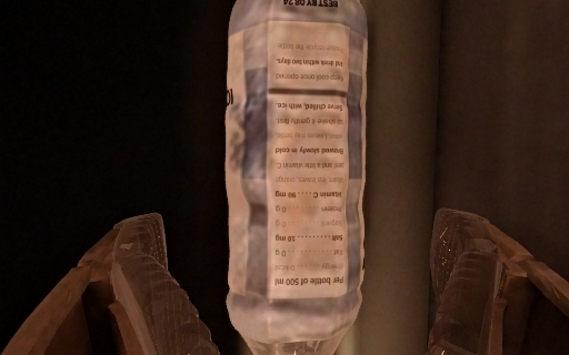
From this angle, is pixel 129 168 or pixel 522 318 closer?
pixel 522 318

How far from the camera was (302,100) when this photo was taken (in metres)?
0.14

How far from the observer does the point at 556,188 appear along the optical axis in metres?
0.11

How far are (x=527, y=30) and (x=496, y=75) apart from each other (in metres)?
0.02

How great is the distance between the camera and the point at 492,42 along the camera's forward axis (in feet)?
0.50

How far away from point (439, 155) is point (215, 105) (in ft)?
0.43

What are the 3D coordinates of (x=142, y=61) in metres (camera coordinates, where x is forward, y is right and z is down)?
(0.204, -0.081, -0.067)

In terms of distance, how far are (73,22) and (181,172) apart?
10.5cm

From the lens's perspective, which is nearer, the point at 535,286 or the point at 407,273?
the point at 535,286

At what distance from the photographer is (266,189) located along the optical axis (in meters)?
0.14

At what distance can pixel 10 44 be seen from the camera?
0.20 m

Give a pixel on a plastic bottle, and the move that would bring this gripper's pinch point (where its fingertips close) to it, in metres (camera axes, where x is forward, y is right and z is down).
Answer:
(315, 138), offset (-0.001, 0.007, -0.035)

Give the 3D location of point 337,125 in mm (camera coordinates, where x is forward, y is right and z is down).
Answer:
(142, 21, -21)

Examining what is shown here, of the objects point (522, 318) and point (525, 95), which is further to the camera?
point (525, 95)

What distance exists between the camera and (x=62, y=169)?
205 mm

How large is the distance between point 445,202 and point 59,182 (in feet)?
0.71

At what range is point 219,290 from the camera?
206 millimetres

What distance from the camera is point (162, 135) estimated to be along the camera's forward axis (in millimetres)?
205
